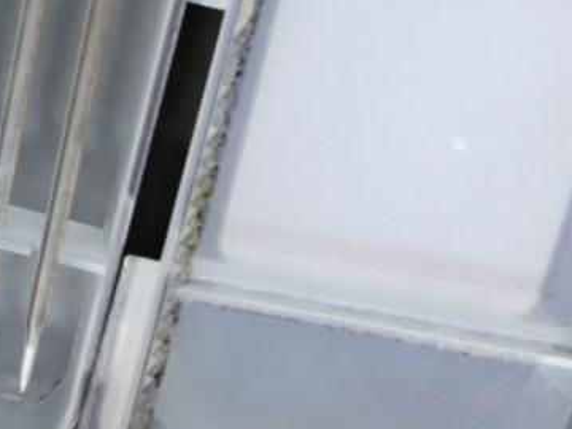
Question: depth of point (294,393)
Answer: 203mm

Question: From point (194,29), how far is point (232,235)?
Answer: 28mm

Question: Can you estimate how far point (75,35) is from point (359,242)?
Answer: 47mm

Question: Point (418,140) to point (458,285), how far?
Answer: 22mm

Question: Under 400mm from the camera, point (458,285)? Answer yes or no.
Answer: Yes

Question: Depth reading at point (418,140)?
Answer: 190mm

